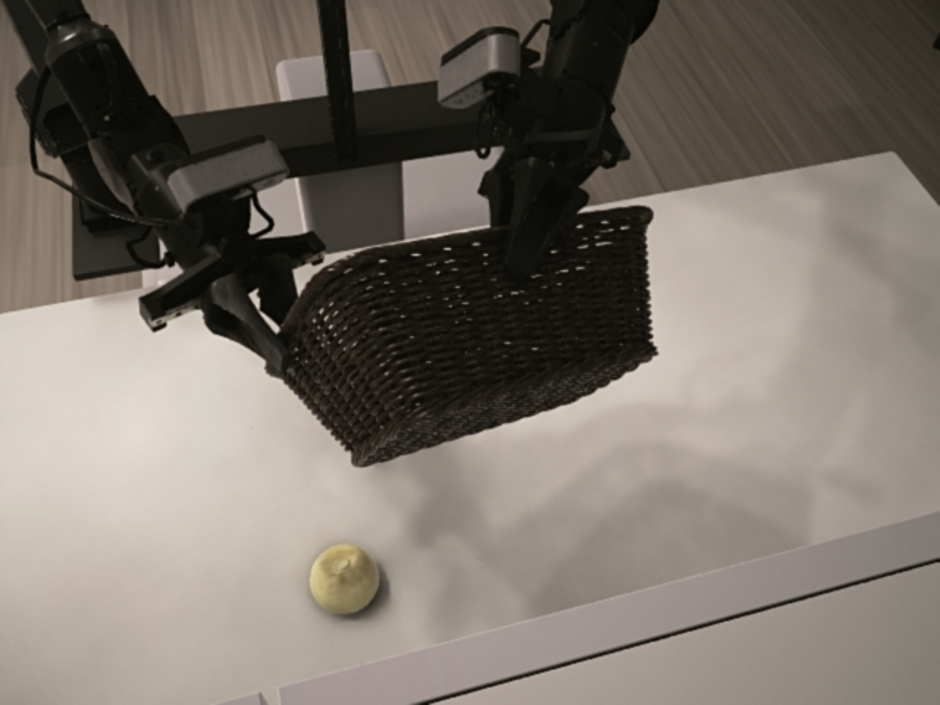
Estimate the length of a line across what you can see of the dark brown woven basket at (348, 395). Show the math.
True span ~ 28.6 cm
Edge pixels: (285, 383), (647, 271)
Apparent span = sqrt((647 - 285)**2 + (383 - 271)**2) = 379 px
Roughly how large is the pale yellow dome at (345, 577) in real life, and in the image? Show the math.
True span ~ 6.1 cm
Edge pixels: (320, 603), (368, 555)
Apparent span = sqrt((368 - 320)**2 + (603 - 555)**2) = 68 px
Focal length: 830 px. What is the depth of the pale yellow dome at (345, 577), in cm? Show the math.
Depth = focal length * true span / apparent span = 830 * 6.1 / 68 = 74.5 cm
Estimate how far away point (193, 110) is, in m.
2.317
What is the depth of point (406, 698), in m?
0.290
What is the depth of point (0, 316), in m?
0.965
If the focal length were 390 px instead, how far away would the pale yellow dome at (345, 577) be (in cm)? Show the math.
Depth = focal length * true span / apparent span = 390 * 6.1 / 68 = 35.0 cm
